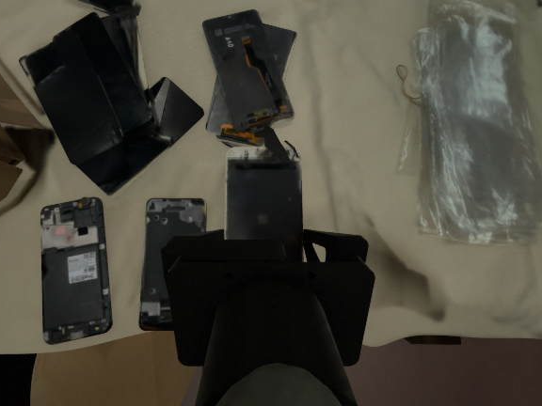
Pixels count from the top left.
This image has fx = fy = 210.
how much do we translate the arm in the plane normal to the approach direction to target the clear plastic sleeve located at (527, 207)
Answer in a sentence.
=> To point right at the clear plastic sleeve located at (527, 207), I need to shift 11.6 inches to the right and 0.7 inches up.
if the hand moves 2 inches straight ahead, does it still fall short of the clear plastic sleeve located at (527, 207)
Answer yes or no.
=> no
